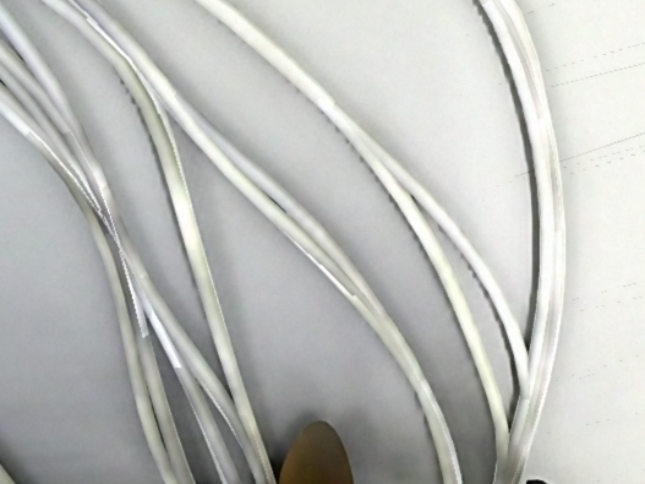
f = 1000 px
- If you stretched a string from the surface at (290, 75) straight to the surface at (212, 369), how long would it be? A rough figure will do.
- about 2 inches
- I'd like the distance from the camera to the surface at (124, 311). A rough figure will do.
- about 6 inches
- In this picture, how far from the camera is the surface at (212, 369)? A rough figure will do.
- about 7 inches
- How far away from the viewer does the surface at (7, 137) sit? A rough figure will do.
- about 6 inches
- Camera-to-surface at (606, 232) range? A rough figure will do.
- about 6 inches
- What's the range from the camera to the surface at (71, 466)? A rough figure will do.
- about 7 inches
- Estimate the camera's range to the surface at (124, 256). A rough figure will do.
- about 6 inches
